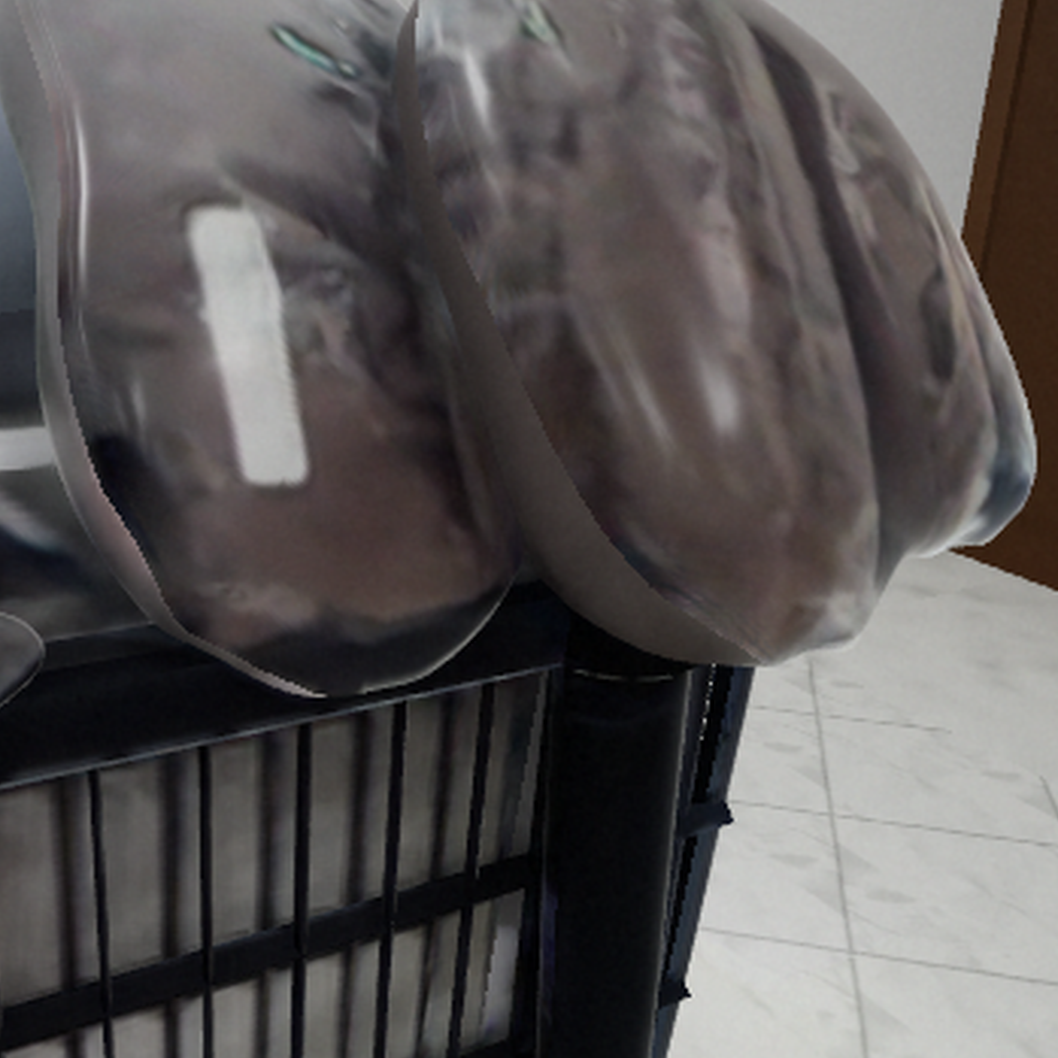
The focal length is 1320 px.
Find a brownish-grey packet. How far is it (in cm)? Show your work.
Position in the image: (341, 507)
Edges: (36, 320), (424, 234)
Apparent span = sqrt((424 - 36)^2 + (320 - 234)^2) = 397 px
Real span ≈ 6.6 cm
Depth = focal length * real span / apparent span = 1320 * 6.6 / 397 = 21.9 cm
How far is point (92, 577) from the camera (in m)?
0.24
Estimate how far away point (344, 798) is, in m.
0.27
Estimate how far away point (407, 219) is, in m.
0.23
